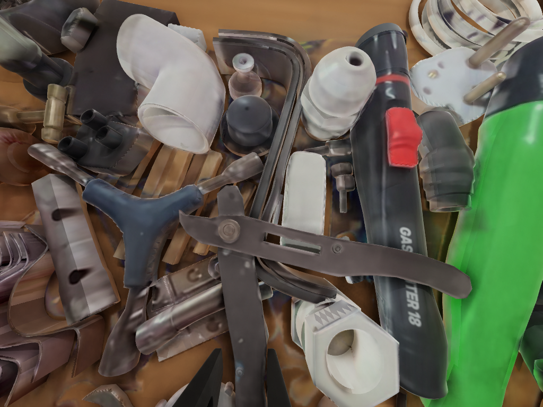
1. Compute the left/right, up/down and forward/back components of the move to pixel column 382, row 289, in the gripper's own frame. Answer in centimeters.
6.6 cm to the right / 2.9 cm up / 1.0 cm forward.
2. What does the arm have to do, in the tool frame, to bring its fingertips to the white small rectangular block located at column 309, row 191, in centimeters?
3.1 cm to the right / 7.5 cm up / 2.4 cm forward.
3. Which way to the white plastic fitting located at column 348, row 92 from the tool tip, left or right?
Right.
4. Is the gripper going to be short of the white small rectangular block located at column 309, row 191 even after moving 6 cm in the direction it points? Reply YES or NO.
NO.
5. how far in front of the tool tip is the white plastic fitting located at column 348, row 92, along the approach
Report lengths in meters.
0.020 m.
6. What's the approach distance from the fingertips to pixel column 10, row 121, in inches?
1.6 in.
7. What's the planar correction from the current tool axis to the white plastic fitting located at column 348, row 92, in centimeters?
4.5 cm to the right / 11.8 cm up.
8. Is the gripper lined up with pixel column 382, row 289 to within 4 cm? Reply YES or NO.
NO.
